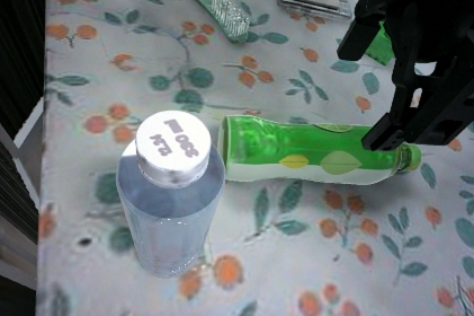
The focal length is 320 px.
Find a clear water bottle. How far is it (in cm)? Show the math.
Pixel: (171, 231)
Endpoints: (122, 207), (214, 211)
Size in pixels = √((214 - 122)² + (211 - 207)²) = 92 px
Physical size ≈ 4.4 cm
Depth = focal length × physical size / size in pixels = 320 × 4.4 / 92 = 15.3 cm
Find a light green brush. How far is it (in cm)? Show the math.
Pixel: (217, 11)
Endpoints: (212, 18), (230, 2)
Size in pixels = √((230 - 212)² + (18 - 2)²) = 24 px
Physical size ≈ 3.1 cm
Depth = focal length × physical size / size in pixels = 320 × 3.1 / 24 = 41.3 cm
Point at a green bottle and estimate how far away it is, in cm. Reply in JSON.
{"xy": [255, 154], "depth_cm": 28.2}
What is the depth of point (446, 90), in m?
0.164
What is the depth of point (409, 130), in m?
0.187
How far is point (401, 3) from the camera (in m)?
0.202
